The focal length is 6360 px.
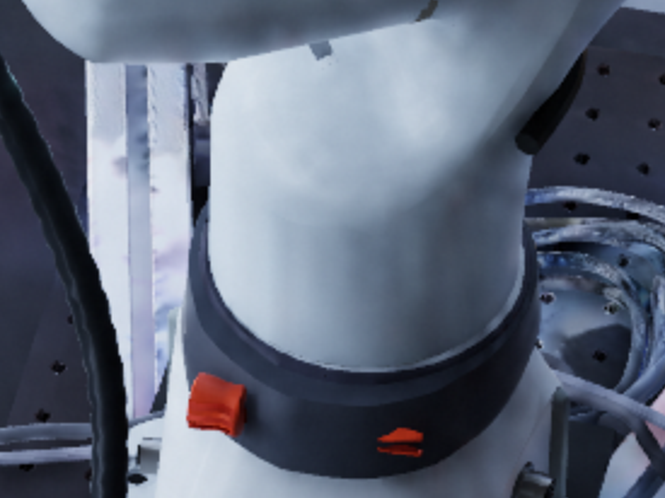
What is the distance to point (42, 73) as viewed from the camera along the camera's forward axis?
2573 mm

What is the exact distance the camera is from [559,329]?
97.05 inches

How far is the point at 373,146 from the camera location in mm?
2144

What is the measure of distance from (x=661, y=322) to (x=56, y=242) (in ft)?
1.303

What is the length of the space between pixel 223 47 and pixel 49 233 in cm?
9.6

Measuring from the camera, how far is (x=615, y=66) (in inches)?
100.87

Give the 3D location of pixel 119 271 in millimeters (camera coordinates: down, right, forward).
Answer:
(9, -81, 2429)

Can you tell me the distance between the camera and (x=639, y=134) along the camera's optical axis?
99.87 inches

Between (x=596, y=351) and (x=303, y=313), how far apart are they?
29.1 centimetres

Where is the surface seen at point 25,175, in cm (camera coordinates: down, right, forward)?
(-2.4, -10.2, 210.6)

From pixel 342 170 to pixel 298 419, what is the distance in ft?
0.332

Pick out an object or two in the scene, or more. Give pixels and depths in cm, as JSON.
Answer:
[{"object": "grey cable", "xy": [629, 395], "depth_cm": 240.3}]

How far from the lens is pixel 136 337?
2.423 meters

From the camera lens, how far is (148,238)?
2458 mm

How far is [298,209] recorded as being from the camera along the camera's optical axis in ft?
7.071
